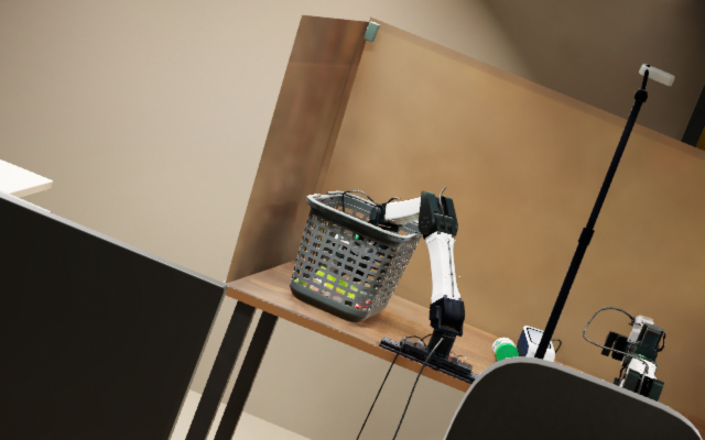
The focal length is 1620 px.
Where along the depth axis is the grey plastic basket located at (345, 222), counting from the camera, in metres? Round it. about 4.3 meters
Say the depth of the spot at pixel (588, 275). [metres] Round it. about 4.9 meters
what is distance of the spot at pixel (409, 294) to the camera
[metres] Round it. about 5.0 meters
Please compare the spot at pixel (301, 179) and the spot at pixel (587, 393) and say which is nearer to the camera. the spot at pixel (587, 393)
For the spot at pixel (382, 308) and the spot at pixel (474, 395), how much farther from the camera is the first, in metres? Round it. about 1.7 meters
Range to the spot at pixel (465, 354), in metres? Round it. about 4.5 meters
